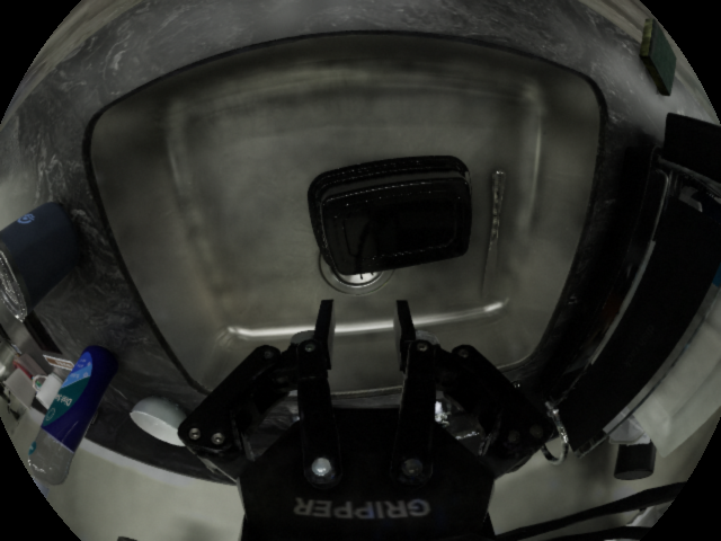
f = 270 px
Which is farther out, the blue mug at x=63, y=258 or the white bowl at x=163, y=411? Answer in a sentence. I think the white bowl.
How far from the camera would you say the black rectangular container at x=410, y=213 is? Tell me briefly. Approximately 308 millimeters.
Guess how far the blue dish soap bottle at x=81, y=380 is from the lens. Answer in a sentence. That's 203 millimeters.
So which is further, the butter knife at x=500, y=182 or the black dish rack at x=656, y=292? Answer in a sentence. The butter knife sits farther back.
From the camera's point of view, is the spot at x=321, y=194 or the spot at x=533, y=54 farther away? Answer in a sentence. The spot at x=321, y=194 lies farther out.
What's the straight distance from the butter knife at x=500, y=182 over to the white bowl at x=163, y=411? Tell me briefly. About 611 millimeters.
